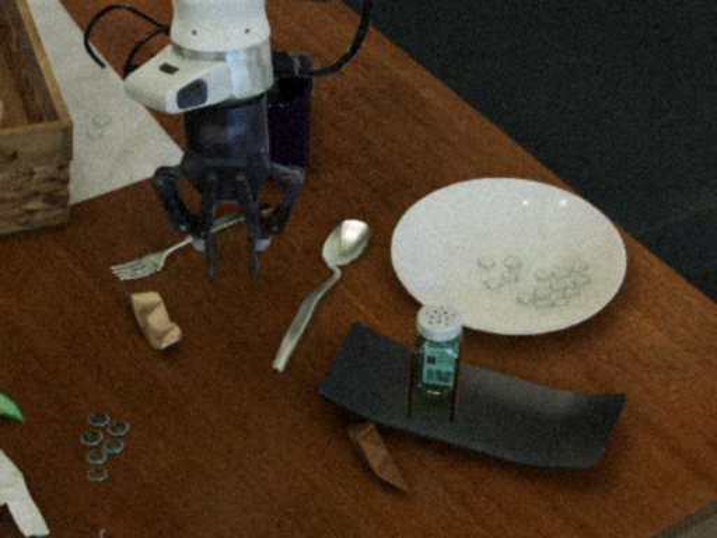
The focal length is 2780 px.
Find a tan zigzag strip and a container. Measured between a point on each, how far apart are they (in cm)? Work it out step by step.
Tan zigzag strip: pixel (157, 318), depth ≈ 252.0 cm
Container: pixel (440, 370), depth ≈ 240.1 cm
Difference in the image plane ≈ 25.7 cm
Depth difference = 252.0 - 240.1 = 11.9 cm
Straight-line distance = sqrt(difference in the image plane^2 + depth difference^2) = sqrt(25.7^2 + 11.9^2) = 28.3 cm
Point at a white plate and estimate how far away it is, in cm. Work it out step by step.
Location: (443, 268)
Opposite edges: (391, 256), (625, 256)
Apparent span = 625 - 391 = 234 px
Physical span ≈ 21.9 cm
Depth = focal length * physical span / apparent span = 2780 * 21.9 / 234 = 260.2 cm
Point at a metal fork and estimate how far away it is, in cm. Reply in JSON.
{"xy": [157, 262], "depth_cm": 260.0}
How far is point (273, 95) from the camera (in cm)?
272.3
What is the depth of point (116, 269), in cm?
259.6
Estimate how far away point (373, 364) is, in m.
2.480
